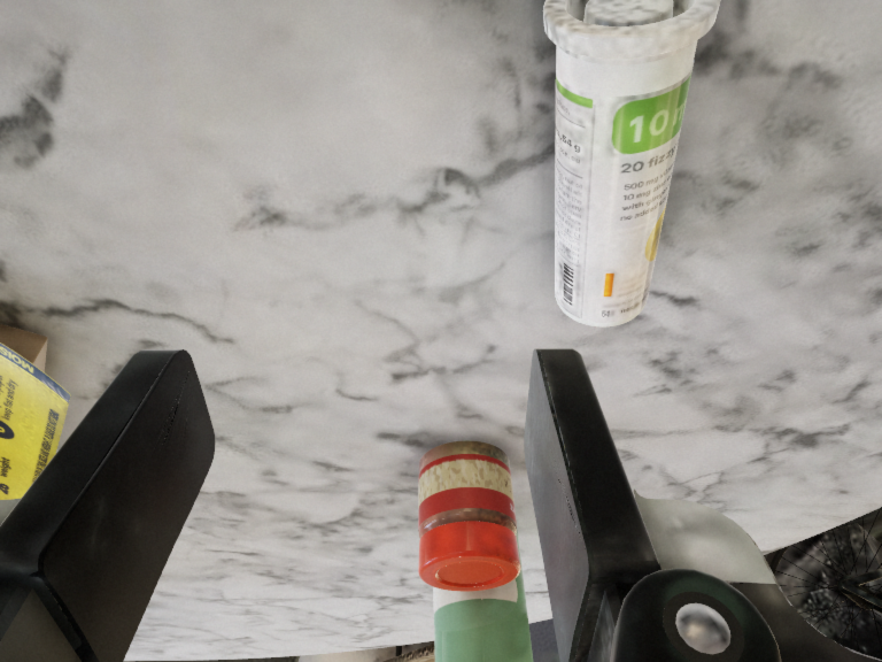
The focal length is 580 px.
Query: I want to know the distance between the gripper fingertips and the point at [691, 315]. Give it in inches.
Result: Around 6.2 in, I'd say.
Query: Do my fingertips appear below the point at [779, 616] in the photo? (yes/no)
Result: No.
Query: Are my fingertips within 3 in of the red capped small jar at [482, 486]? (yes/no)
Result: no
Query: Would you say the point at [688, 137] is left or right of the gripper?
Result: Hmm, right.
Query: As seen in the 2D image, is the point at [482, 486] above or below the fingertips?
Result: The point at [482, 486] appears below the fingertips in the 2D image.
